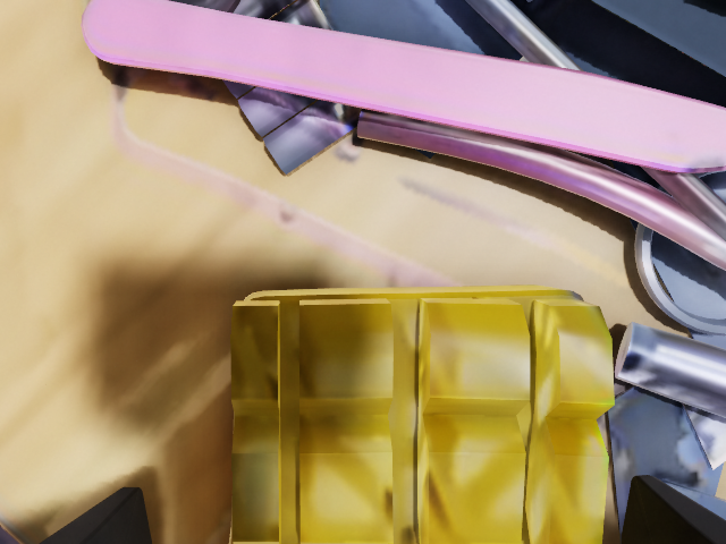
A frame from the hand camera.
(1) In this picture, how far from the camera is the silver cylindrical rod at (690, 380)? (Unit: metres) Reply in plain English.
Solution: 0.110 meters from the camera.
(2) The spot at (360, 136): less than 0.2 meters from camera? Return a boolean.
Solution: True
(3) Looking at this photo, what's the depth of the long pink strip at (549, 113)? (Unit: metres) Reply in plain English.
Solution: The long pink strip at (549, 113) sits about 0.104 meters away.
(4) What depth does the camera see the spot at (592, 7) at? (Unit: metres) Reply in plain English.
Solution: About 0.116 meters.
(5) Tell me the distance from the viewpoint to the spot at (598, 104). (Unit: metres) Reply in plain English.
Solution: Depth: 0.104 meters.
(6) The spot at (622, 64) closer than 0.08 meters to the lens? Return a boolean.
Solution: False
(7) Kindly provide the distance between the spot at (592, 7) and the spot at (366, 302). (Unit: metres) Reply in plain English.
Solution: My estimate is 0.064 meters.
